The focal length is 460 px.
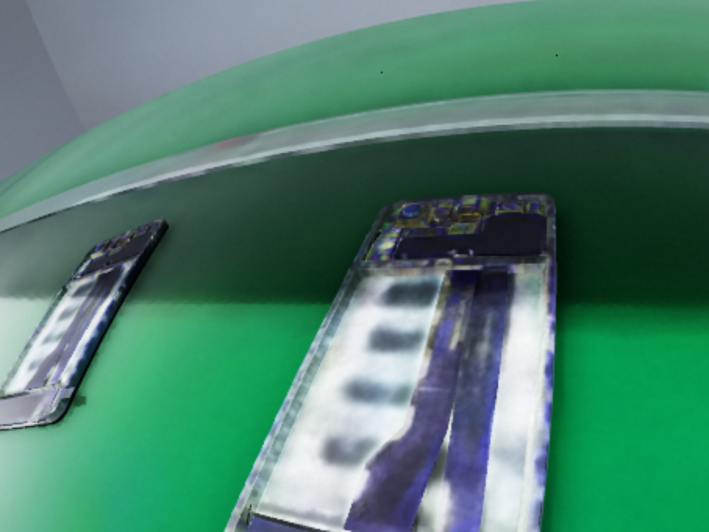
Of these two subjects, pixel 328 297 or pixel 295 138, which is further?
pixel 295 138

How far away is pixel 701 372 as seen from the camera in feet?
0.316

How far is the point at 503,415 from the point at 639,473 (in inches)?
1.48

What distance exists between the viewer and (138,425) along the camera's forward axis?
0.498 ft

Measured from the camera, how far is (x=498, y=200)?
0.183 meters

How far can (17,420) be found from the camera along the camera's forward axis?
0.567 feet

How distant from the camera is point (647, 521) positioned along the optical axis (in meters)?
0.074

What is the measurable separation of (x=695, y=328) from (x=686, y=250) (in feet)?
0.130

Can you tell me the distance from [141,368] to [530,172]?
19.9 centimetres

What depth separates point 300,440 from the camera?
0.120m

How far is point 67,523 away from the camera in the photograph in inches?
4.82

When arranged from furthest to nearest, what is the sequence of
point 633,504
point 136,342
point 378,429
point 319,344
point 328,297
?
point 136,342 → point 328,297 → point 319,344 → point 378,429 → point 633,504

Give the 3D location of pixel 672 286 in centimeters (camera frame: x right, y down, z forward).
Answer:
(10.3, 0.5, 12.3)

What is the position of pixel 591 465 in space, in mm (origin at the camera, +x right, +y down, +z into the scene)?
(56, 47, 90)

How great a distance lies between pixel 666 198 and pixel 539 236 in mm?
67

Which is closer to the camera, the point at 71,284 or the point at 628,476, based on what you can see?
the point at 628,476

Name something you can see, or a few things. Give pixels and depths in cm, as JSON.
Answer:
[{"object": "rectangular electronic assembly", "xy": [36, 389], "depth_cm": 18.4}]

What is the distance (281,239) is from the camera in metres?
0.226
